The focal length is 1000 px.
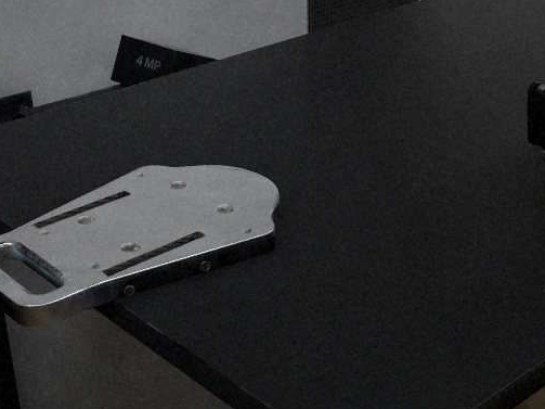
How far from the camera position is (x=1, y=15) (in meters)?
1.566

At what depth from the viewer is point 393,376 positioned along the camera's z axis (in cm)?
69.5

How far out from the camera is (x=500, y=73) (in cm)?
125.3

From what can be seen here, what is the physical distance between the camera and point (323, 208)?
36.59 inches

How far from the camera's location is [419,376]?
69.5 centimetres

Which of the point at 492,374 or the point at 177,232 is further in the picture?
the point at 177,232

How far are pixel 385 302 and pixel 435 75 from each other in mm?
539

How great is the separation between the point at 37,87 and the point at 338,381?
1096 mm

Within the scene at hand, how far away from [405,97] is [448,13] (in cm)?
36.5

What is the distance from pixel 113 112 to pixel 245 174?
0.277 meters

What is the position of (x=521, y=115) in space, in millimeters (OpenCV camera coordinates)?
(279, -99, 1124)

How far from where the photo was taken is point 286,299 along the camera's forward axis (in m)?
0.789

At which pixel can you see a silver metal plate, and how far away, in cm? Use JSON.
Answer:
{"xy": [139, 251], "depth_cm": 82.6}

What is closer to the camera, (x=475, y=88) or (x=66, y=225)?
(x=66, y=225)

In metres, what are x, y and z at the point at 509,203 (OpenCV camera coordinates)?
(0.220, -0.001, 0.930)

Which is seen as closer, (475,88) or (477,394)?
(477,394)

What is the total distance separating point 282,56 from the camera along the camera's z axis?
1.335 m

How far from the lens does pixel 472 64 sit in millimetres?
1285
